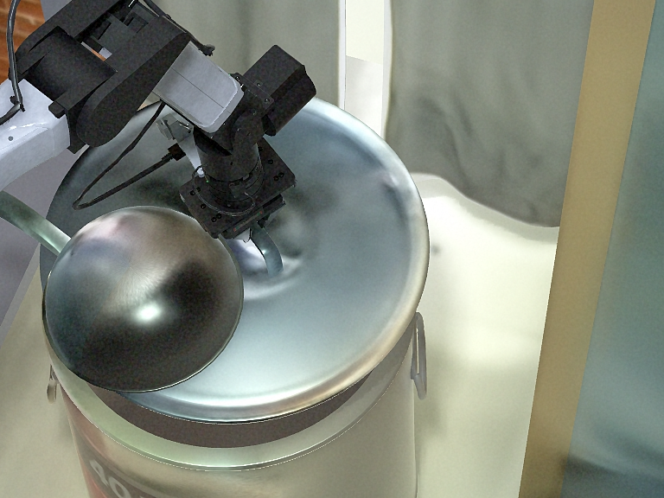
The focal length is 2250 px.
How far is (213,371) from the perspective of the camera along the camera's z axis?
2.26 metres

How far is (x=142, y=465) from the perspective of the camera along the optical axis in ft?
7.76

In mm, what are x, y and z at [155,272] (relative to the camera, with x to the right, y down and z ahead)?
(-175, 24, 2234)

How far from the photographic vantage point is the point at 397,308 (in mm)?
2300

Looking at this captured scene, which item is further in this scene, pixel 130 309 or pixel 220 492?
pixel 220 492

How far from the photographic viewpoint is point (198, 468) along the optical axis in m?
2.31

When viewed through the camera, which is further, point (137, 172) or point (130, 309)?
point (137, 172)

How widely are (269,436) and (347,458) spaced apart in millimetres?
437

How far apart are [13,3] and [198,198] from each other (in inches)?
18.04

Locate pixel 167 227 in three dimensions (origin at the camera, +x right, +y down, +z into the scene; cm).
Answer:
(-16.6, -2.1, 226.6)

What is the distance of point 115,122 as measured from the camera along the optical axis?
185.9 centimetres

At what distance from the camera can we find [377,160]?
2.39 metres

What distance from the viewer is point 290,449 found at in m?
2.32

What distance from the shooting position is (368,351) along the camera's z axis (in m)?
2.28

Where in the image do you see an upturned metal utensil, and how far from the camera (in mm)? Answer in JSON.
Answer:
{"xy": [125, 329], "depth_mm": 2221}

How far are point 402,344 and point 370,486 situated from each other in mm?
219

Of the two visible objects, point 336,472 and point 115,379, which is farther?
point 336,472

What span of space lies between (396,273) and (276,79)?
28.5cm
